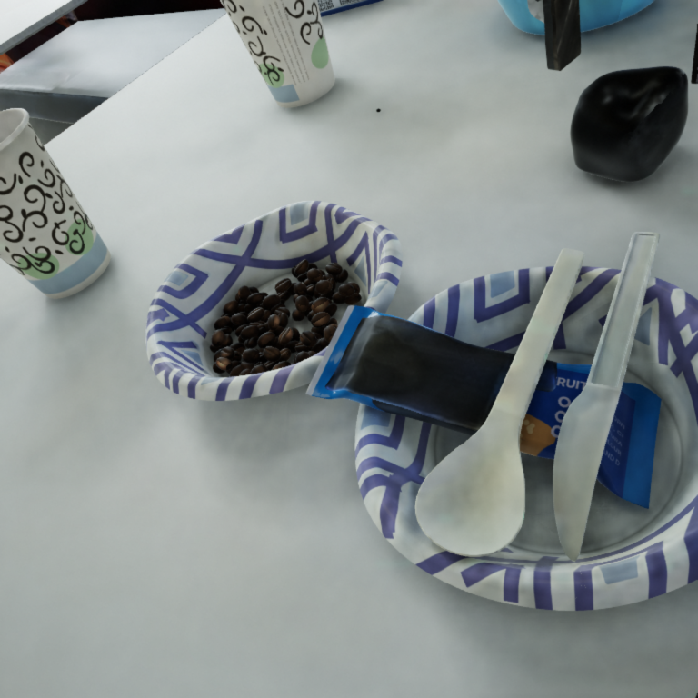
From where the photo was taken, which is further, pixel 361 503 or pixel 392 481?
pixel 361 503

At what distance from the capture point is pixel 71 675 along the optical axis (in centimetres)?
24.3

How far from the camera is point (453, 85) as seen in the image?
470mm

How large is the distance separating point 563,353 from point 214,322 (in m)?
0.20

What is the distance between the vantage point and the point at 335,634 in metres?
0.22

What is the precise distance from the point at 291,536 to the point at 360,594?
42 millimetres

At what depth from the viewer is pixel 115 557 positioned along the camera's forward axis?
27.4 cm

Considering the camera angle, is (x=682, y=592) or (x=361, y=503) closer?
(x=682, y=592)

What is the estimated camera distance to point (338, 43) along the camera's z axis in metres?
0.61

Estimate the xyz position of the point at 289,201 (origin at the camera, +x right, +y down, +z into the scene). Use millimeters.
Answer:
(-44, -110, 434)

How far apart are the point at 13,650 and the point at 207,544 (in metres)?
0.10

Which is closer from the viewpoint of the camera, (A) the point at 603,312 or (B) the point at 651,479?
(B) the point at 651,479

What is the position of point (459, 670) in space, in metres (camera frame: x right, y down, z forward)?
(0.038, 0.110, 0.199)

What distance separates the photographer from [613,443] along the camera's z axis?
0.22 meters

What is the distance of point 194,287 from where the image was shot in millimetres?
354

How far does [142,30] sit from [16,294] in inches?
69.23

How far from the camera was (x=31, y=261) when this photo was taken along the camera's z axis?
414 millimetres
